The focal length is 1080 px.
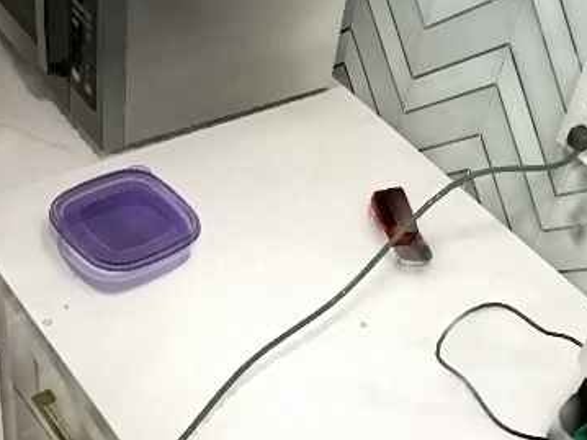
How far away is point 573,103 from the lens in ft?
4.57

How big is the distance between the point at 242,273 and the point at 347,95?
0.47 metres

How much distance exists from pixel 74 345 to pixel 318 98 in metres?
0.65

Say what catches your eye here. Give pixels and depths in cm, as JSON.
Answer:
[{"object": "purple lid", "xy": [139, 203], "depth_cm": 141.1}]

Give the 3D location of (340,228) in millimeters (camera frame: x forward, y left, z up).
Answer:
(1523, -67, -12)

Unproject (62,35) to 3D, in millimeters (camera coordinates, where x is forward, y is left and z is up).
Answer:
(1524, 320, 256)

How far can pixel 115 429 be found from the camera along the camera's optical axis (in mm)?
1211

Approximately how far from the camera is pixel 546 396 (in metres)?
1.34

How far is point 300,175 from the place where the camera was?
5.246 ft

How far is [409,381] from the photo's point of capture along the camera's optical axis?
1.32 m

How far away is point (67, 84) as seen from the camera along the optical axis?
1566mm

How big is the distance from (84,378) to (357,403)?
324mm

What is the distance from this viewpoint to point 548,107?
1438mm

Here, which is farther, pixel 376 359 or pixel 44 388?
pixel 44 388

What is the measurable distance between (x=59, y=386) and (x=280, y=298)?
0.996 feet

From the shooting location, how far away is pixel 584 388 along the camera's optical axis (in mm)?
1268
